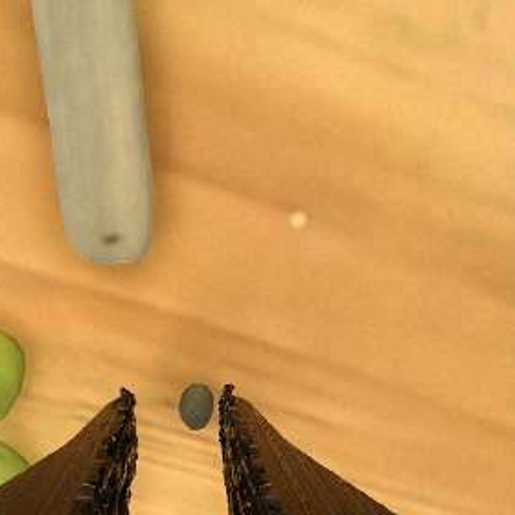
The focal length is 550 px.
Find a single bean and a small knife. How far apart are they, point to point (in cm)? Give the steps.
Single bean: pixel (195, 401), depth ≈ 13.5 cm
Small knife: pixel (113, 118), depth ≈ 10.8 cm
Gap across the image ≈ 6.7 cm
Depth gap = 13.5 − 10.8 = 2.7 cm
Distance = √(gap across the image² + depth gap²) = √(6.7² + 2.7²) = 7.2 cm
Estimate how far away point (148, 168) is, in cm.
11.4
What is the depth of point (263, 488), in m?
0.077
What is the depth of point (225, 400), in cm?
12.1
